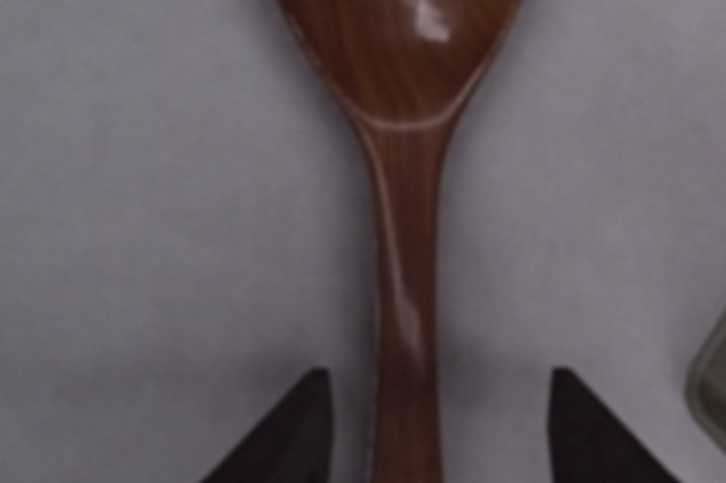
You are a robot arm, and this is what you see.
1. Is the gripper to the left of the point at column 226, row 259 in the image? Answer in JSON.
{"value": false}
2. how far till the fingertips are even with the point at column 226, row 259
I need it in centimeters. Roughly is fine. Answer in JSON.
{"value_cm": 1}
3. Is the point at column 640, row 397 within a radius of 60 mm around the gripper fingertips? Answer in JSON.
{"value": true}
